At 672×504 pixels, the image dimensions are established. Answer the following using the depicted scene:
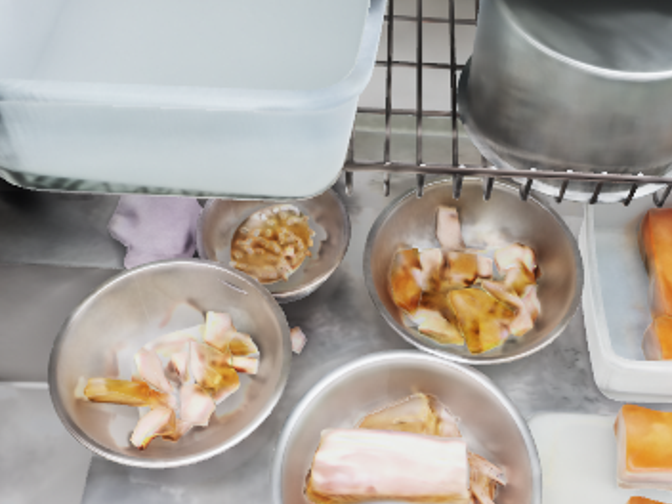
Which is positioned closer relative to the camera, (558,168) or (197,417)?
(558,168)

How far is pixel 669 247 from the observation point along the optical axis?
1.022 m

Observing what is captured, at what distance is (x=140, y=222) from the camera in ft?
3.583

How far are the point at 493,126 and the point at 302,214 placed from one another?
19.07 inches

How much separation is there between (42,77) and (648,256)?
729 millimetres

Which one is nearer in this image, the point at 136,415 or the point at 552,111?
the point at 552,111

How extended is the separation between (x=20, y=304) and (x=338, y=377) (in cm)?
49.5

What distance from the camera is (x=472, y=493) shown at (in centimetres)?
88.3

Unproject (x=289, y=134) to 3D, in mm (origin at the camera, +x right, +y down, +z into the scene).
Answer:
(-27, -69, 515)

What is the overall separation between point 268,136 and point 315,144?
29 mm

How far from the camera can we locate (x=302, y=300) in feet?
3.467

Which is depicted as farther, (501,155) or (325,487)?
(325,487)

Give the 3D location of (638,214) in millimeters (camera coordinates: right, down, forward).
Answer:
(386, -48, 1073)

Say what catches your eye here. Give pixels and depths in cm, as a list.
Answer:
- white plastic tub [619, 298]: 104.3 cm
- pink pork belly strip [394, 466]: 84.9 cm

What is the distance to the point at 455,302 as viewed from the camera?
100.2 centimetres

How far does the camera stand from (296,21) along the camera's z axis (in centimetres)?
70.2

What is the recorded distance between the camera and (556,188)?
618mm

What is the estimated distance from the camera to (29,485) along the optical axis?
4.249ft
